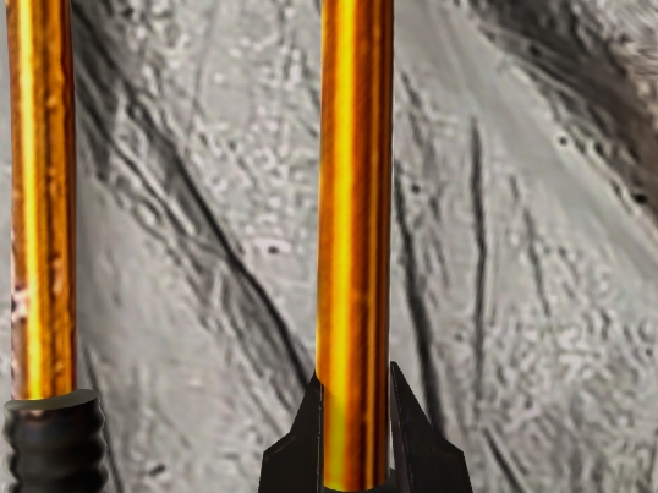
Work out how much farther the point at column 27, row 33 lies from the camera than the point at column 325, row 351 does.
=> 3.2 centimetres, approximately.
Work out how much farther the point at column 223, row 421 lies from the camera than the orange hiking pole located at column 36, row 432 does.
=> 2.8 centimetres, approximately.
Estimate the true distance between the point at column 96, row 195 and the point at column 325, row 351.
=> Looks like 10.5 centimetres.
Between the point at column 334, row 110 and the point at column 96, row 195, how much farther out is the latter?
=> The point at column 96, row 195 is 5.4 centimetres farther back.
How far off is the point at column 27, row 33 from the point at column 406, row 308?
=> Approximately 14.7 centimetres.
